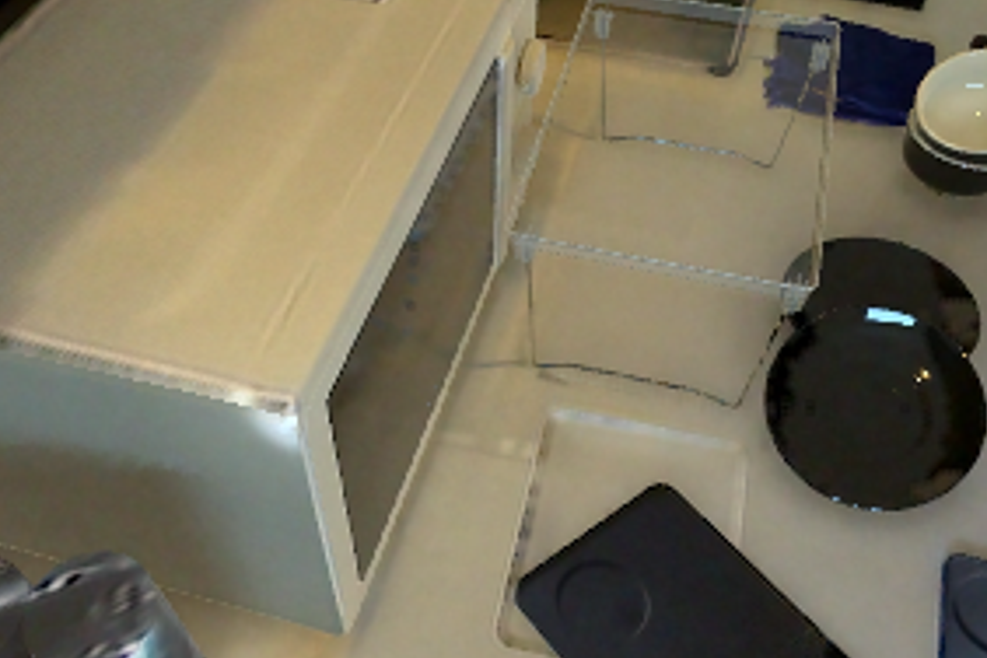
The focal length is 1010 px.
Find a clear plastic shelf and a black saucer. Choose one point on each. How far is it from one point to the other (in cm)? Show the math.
Clear plastic shelf: pixel (645, 96), depth ≈ 79.3 cm
Black saucer: pixel (883, 432), depth ≈ 72.9 cm
Difference in the image plane ≈ 30.8 cm
Depth difference = 79.3 - 72.9 = 6.4 cm
Total distance = √(difference in the image plane² + depth difference²) = √(30.8² + 6.4²) = 31.5 cm
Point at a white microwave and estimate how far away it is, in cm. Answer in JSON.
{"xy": [316, 218], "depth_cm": 52.9}
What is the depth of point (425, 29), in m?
0.636
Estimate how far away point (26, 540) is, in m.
0.655
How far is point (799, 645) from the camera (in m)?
0.647
